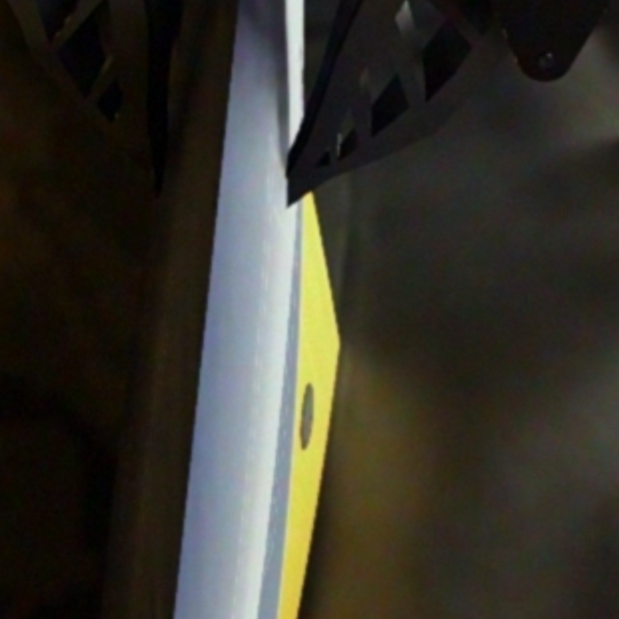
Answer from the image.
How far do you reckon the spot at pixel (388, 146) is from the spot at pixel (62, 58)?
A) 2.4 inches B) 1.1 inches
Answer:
A) 2.4 inches
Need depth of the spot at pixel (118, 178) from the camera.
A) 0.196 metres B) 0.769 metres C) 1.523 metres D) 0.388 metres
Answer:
A) 0.196 metres
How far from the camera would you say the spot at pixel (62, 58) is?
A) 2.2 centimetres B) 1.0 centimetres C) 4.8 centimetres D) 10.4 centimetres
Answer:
D) 10.4 centimetres
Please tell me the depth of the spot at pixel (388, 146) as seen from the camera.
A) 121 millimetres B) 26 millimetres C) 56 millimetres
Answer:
A) 121 millimetres
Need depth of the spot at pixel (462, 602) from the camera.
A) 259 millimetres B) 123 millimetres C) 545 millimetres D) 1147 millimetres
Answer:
C) 545 millimetres
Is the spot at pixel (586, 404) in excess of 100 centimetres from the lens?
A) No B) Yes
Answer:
A) No
